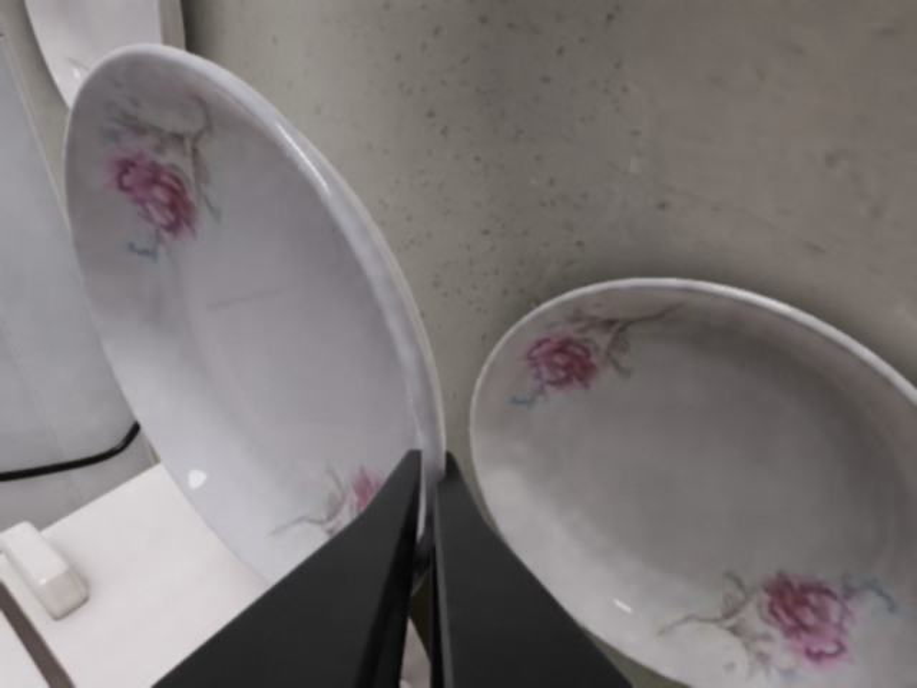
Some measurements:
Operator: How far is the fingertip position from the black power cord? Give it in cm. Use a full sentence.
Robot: The straight-line distance between the gripper tips and the black power cord is 35.5 centimetres.
